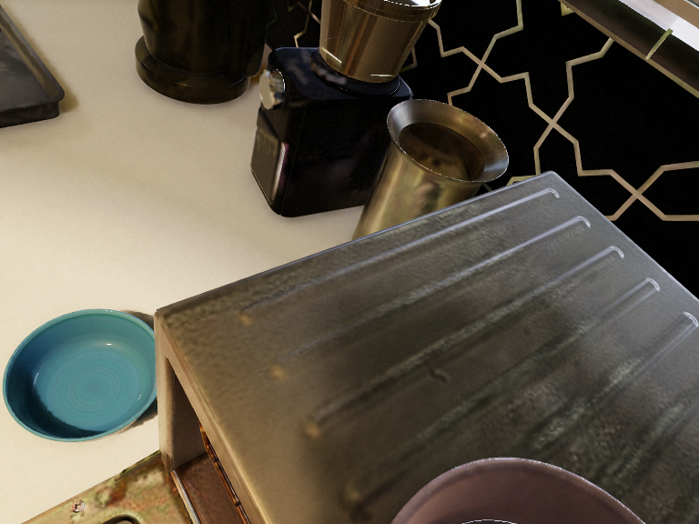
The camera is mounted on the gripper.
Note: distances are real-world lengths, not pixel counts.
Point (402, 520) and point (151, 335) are 0.35 metres apart.
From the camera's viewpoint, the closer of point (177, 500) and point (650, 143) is point (177, 500).
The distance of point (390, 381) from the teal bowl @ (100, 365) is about 0.33 metres.
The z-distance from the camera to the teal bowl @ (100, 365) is 0.44 metres.
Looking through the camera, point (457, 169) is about 0.56 metres away.
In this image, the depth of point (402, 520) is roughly 0.14 metres.
